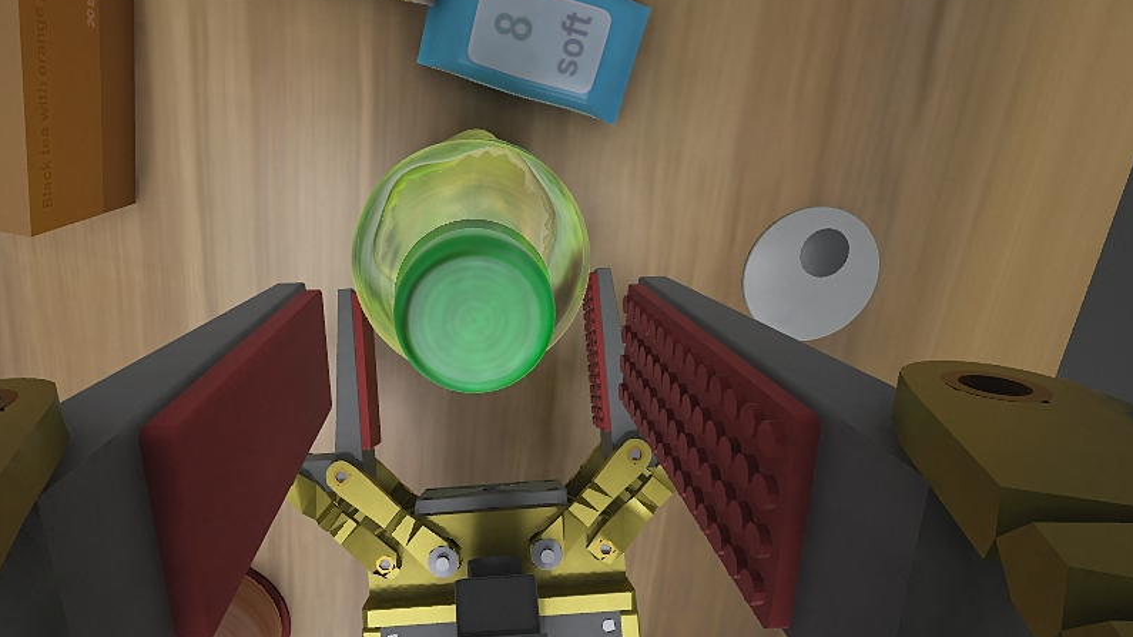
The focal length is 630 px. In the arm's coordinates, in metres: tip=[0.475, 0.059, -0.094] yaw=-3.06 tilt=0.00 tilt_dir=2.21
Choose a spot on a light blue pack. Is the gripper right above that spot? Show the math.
Light blue pack: at (499, 44)
Going straight down, the gripper lands at: (473, 338)
Gap right in the image: about 0.015 m
Gap up in the image: about 0.075 m
Image right, in the arm's axes = (cos(yaw), sin(yaw)) = (cos(-3.06), sin(-3.06)) = (-0.997, -0.082)
Image up, in the arm's axes = (-sin(yaw), cos(yaw)) = (0.082, -0.997)
Move = gap right * image right + gap up * image up = 0.015 * (-0.997, -0.082) + 0.075 * (0.082, -0.997) = (-0.009, -0.076) m
New position = tip + move = (0.475, 0.059) + (-0.009, -0.076) = (0.466, -0.017) m
Distance to move = sqrt((-0.009)^2 + (-0.076)^2) = 0.077 m
Lined up (within 0.02 m)? 0.077 >= 0.02, so no
